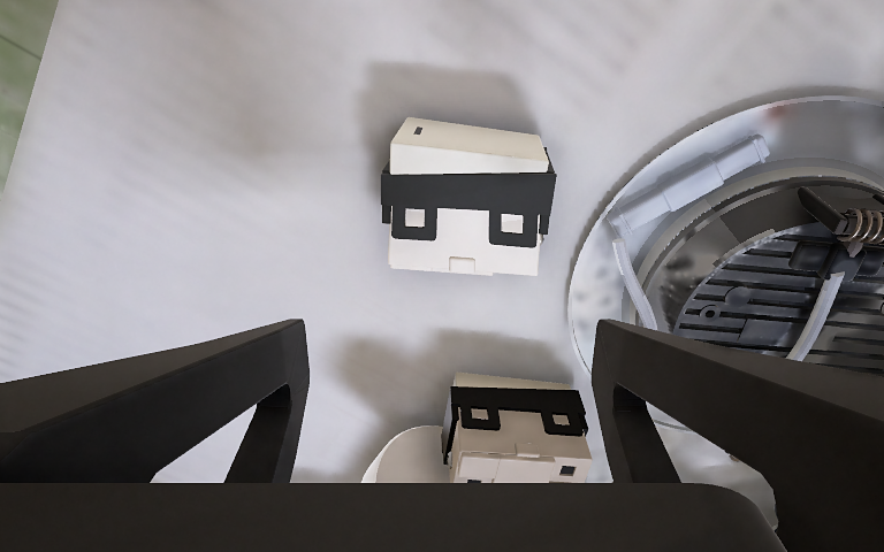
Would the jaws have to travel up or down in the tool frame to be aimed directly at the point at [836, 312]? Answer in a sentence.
For pointing at the point at [836, 312], the required vertical shift in the gripper's own frame is down.

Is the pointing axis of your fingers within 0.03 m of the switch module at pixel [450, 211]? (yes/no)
Yes.

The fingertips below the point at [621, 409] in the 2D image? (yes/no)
No.

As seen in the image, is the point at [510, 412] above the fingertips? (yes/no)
No.

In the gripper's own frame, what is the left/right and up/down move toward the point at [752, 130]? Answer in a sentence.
Aligning the claw with the point at [752, 130] in the end effector's frame takes 0.079 m right and 0.033 m up.

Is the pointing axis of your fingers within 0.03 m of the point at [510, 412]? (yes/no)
No.

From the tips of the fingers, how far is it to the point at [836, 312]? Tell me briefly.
Distance from the fingertips to the point at [836, 312]: 0.113 m.

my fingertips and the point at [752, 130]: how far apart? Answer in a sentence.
Measured from the fingertips, the point at [752, 130] is 0.102 m away.

